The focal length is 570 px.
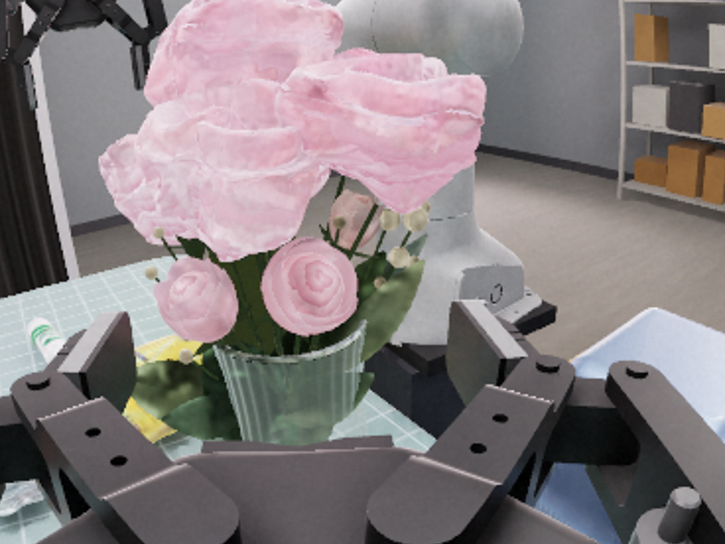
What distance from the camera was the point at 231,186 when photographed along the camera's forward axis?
0.139 meters

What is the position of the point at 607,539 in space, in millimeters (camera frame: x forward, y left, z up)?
(526, -269, -282)

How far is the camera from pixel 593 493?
1.762 ft

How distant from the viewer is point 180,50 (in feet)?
0.522

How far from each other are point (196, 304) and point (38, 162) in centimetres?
158.5

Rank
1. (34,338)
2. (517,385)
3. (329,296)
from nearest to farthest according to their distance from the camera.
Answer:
1. (517,385)
2. (329,296)
3. (34,338)

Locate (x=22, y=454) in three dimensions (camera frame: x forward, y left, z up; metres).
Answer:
(0.093, 0.065, -0.037)

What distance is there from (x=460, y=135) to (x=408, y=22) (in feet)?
1.196

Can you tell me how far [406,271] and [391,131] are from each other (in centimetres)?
8.8

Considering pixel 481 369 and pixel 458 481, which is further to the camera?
pixel 481 369

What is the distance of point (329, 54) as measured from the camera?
189 mm

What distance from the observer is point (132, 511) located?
0.058 metres

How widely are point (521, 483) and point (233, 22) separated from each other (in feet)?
0.475

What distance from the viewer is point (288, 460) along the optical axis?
3.26 inches

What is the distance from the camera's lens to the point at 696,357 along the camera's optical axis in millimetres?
523

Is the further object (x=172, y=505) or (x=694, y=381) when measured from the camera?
(x=694, y=381)

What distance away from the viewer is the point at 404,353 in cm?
61.8

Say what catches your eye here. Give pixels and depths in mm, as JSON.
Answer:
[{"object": "pink flowers", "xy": [221, 188], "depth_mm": 141}]
